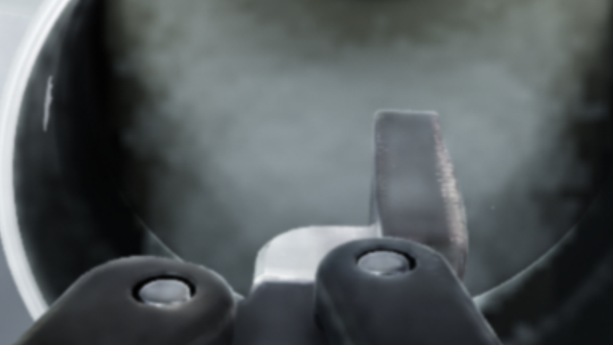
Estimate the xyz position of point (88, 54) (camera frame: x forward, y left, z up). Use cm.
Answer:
(20.6, 3.2, 1.7)

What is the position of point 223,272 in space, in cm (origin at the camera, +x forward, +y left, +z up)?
(21.4, 1.3, -1.5)

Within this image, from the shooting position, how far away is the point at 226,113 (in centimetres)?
27.4

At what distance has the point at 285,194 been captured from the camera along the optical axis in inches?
9.95

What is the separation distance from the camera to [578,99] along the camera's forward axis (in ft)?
0.78

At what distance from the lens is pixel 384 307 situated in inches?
4.60

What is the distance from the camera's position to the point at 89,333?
11.3 cm

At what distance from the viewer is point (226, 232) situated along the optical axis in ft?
0.74

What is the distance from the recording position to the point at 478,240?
0.23m

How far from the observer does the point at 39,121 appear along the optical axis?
170mm

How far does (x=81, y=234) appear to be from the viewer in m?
0.18

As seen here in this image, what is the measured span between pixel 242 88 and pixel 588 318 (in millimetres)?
126

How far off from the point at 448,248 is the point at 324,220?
0.11m

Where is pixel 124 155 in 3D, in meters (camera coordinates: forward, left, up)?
(0.215, 0.028, 0.003)
